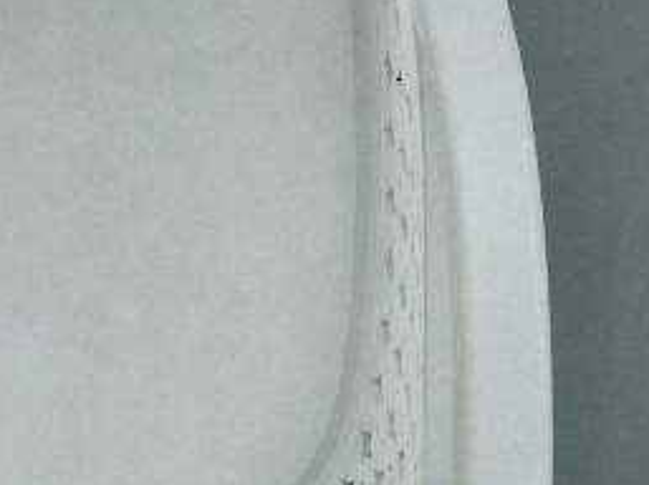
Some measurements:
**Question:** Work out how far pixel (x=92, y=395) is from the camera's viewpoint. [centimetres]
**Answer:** 35.2

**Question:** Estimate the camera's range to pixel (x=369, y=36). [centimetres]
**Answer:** 32.6

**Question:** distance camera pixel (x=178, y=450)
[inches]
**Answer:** 14.0

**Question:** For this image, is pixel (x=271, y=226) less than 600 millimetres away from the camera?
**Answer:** Yep

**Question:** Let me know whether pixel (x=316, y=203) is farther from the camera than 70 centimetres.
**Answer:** Nope

